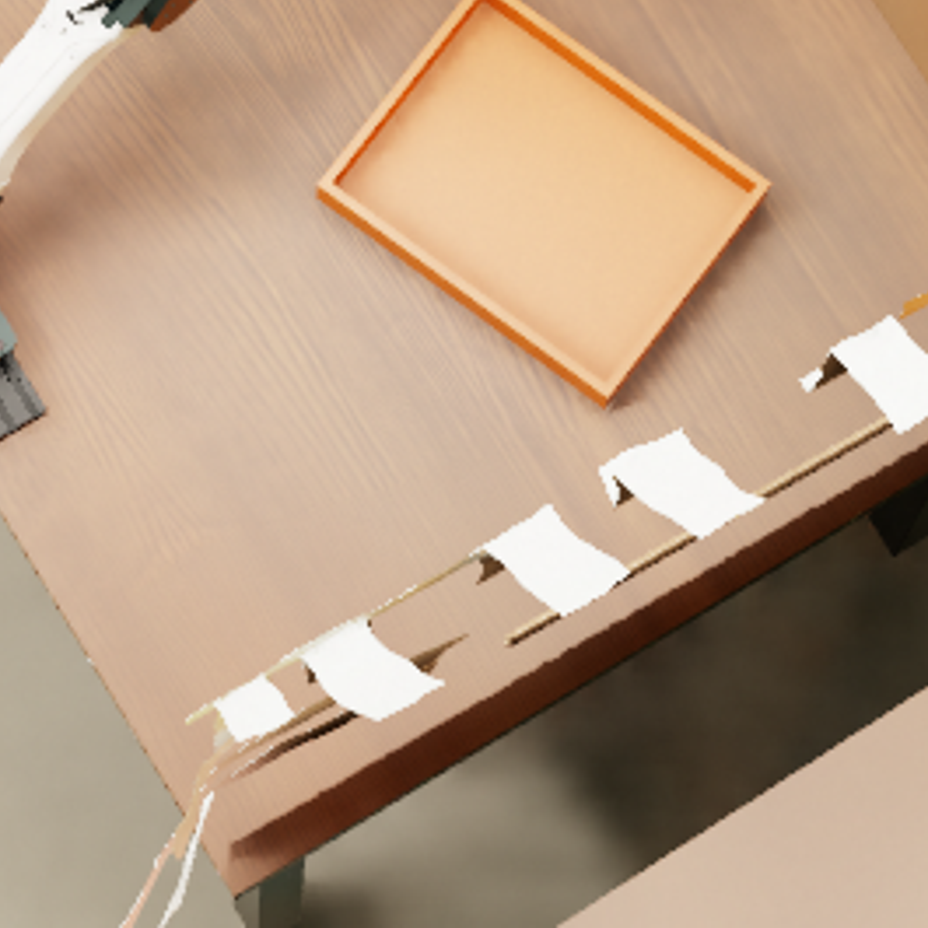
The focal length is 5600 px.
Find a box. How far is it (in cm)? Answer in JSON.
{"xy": [597, 236], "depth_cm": 438.8}
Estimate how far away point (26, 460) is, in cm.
432.0
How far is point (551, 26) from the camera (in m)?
4.40
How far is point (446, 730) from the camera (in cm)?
427.8
